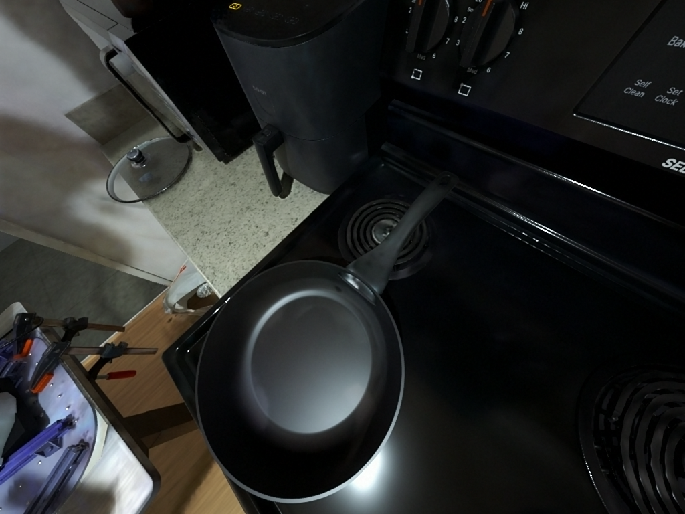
How far apart are the pan at (336,341) and the glass lid at (127,185) in real space, point to point (centimetres)? 73.3 centimeters or so.
What's the range from the camera to the pan at (336,341) (centimetres)? The camera is 32.8 centimeters from the pan at (336,341).
how far the air fryer at (327,156) from pixel (224,134)
Use centimetres. About 33.6 centimeters, straight-line.
Give the depth of the air fryer at (327,156) relative to the camera. Use centimetres. Depth: 41.3 centimeters.
